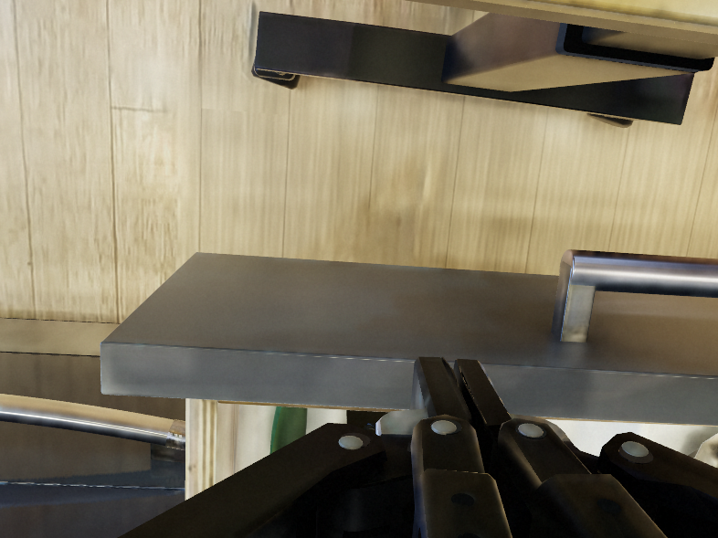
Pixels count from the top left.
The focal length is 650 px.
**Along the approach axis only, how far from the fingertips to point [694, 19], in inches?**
1.0

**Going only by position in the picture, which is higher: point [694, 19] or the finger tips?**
point [694, 19]

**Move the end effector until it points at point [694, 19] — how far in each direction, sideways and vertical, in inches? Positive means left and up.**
-2.7, 3.7

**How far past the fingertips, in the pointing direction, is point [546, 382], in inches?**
2.1

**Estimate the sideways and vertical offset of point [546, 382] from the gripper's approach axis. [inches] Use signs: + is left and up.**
-1.8, -0.8

